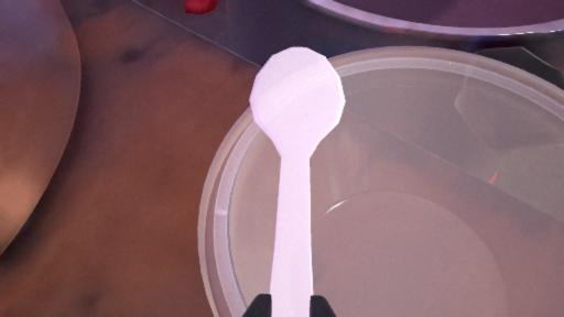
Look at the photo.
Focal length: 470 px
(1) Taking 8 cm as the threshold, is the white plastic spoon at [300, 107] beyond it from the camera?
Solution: yes
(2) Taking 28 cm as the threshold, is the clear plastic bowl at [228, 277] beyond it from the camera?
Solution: no
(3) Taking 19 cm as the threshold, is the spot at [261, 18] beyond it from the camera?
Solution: yes
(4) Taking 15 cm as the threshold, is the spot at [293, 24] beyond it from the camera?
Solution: yes
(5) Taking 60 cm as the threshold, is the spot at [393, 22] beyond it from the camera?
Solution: no
